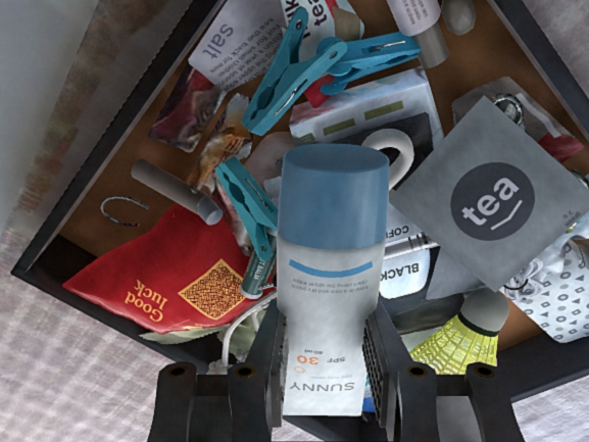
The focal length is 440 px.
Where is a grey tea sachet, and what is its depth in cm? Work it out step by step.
Pixel: (509, 224)
Edge pixels: (435, 148), (546, 247)
Size in pixels = √((546 − 435)² + (247 − 148)²) = 149 px
True size ≈ 7.6 cm
Distance = focal length × true size ÷ size in pixels = 440 × 7.6 ÷ 149 = 22.4 cm
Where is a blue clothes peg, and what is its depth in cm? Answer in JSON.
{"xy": [286, 81], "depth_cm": 19.4}
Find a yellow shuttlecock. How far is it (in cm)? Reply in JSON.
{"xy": [482, 303], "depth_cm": 26.0}
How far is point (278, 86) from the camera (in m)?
0.196
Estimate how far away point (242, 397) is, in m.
0.121
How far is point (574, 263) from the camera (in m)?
0.283
